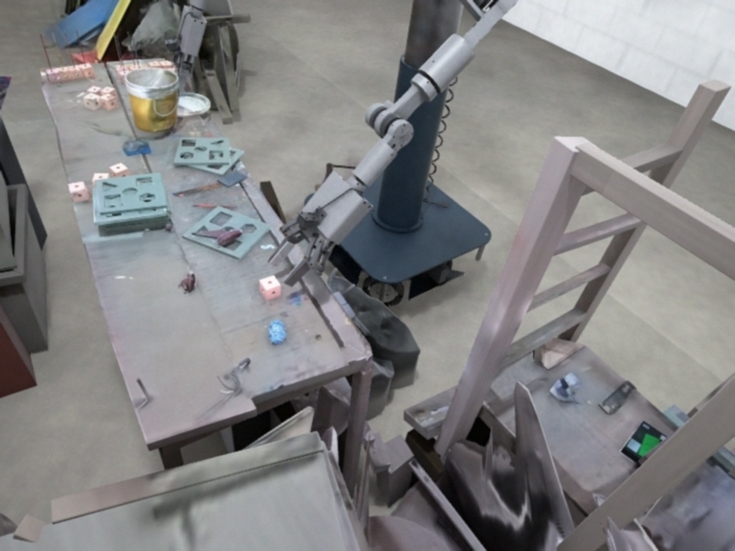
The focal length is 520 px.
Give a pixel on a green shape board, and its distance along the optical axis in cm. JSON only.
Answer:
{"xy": [245, 243], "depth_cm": 107.2}

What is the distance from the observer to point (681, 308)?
2099 mm

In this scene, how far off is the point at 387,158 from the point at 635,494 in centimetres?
64.8

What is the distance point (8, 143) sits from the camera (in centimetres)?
169.6

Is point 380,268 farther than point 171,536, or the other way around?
point 380,268

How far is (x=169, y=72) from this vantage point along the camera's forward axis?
1.351 meters

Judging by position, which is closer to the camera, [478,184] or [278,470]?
[278,470]

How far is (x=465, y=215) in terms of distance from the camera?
1.945 m

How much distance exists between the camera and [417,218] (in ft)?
6.048

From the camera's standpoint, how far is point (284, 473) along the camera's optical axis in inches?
21.93

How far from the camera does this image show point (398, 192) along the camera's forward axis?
5.671 ft

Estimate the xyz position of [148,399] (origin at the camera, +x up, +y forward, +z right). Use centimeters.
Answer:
(-18.9, 80.0, -33.4)

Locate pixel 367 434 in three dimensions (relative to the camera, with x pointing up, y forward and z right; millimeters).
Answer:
(-351, 1154, -1)

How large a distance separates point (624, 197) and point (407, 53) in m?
0.993

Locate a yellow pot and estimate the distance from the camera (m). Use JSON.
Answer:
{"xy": [161, 105], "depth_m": 1.307}

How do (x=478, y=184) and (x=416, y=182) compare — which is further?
(x=478, y=184)

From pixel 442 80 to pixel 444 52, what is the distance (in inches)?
1.88

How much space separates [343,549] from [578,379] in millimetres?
854

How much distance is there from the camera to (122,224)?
105.7cm
